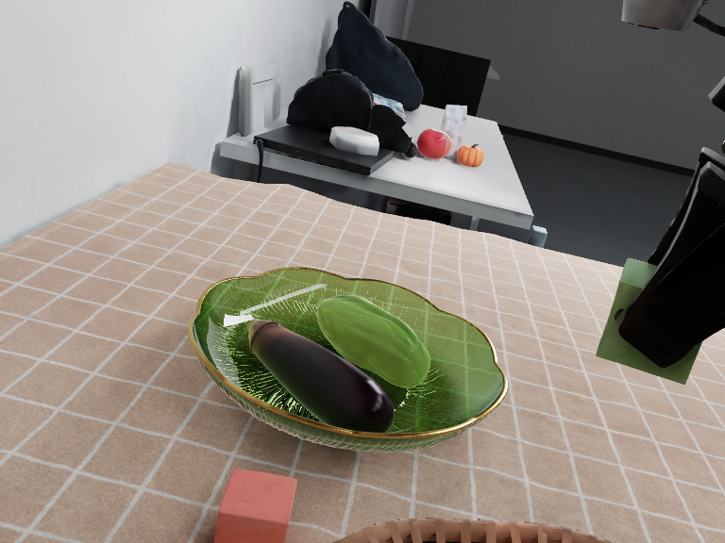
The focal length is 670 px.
<question>Kindly provide the distance between the purple eggplant near column 366, row 403 and the laptop near column 299, row 138. Measure in millimetres. Format: JSON</question>
<answer>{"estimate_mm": 973}</answer>
<question>Which has the larger distance to the camera, the purple eggplant near column 366, row 403 or the green cucumber near column 397, row 354? Format: JSON</question>
<answer>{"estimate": "green cucumber"}</answer>
<question>How far away does the black cap near column 350, row 95 sit from the point where this was shot in millimetres? Format: JSON</question>
<answer>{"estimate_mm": 1390}</answer>
<question>How far would I have to move to get from the green cucumber near column 397, row 354 to the black cap near column 350, row 95 in a straight line in millimetres? Format: JSON</question>
<answer>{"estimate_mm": 992}</answer>
<question>Does the point at column 114, row 262 or the laptop near column 299, row 138 sit farther from the camera? Format: JSON</question>
<answer>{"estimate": "laptop near column 299, row 138"}</answer>
<question>Tell me the distance from the viewpoint to the point at column 264, row 481. Measure in millimetres. Format: JSON</question>
<answer>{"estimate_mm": 356}</answer>
<question>I'd like the distance from the camera to the point at column 31, row 85. Measure in millimetres. Format: JSON</question>
<answer>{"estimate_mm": 641}</answer>
